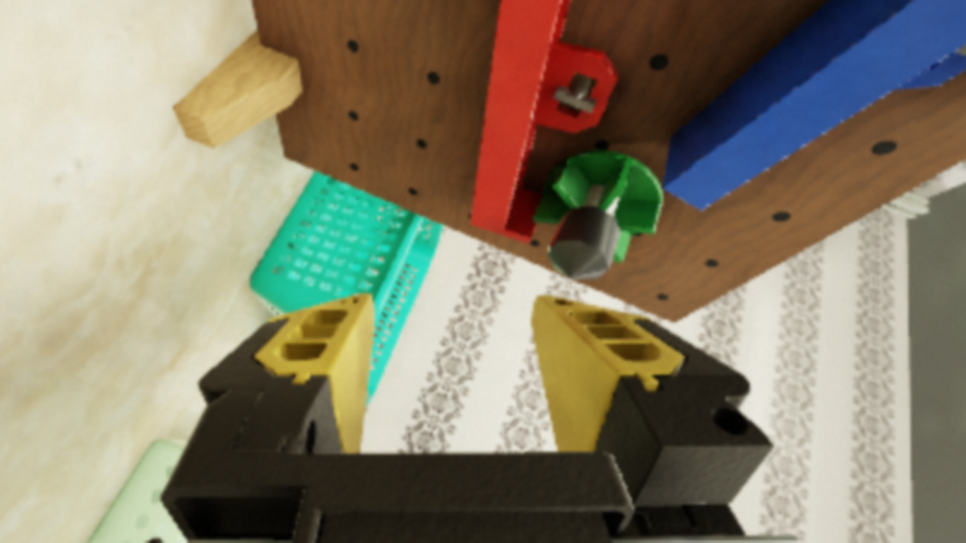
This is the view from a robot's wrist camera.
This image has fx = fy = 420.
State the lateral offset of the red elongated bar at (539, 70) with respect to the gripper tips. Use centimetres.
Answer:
right: 2.7 centimetres
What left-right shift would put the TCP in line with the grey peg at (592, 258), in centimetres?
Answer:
right: 5.7 centimetres
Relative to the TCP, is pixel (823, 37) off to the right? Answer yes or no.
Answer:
yes
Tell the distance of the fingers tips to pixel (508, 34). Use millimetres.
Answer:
about 90 millimetres
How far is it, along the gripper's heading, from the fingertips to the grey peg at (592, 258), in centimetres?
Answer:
about 2.8 centimetres
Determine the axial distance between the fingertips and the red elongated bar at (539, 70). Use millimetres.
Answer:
about 34 millimetres
